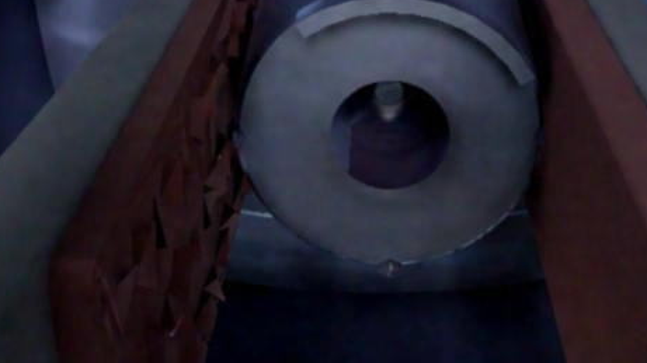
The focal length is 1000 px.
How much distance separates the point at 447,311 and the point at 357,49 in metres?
0.057

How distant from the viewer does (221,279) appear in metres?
0.075

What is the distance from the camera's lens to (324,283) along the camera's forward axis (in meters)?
0.128

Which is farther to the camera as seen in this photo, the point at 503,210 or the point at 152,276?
the point at 503,210

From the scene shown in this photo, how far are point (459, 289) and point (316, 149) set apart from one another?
55mm

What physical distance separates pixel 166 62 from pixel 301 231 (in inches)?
0.84

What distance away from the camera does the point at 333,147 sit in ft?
0.257

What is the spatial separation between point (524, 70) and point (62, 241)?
38mm

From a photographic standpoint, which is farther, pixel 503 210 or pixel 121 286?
pixel 503 210

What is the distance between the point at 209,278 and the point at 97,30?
0.171ft

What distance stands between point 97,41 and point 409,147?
0.150ft

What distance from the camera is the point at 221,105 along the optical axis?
0.076 m

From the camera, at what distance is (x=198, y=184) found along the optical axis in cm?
6.5

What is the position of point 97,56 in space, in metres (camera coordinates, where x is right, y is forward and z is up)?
(-0.014, 0.065, 0.008)

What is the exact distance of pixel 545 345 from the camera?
11.4 cm

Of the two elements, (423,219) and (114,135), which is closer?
(114,135)

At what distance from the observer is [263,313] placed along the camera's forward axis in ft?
0.404

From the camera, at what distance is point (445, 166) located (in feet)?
0.255

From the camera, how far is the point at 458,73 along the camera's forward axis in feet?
0.243

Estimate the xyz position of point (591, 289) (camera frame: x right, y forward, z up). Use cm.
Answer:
(1.6, 5.8, -0.6)

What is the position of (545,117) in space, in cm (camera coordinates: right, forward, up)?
(1.7, 7.5, 0.5)
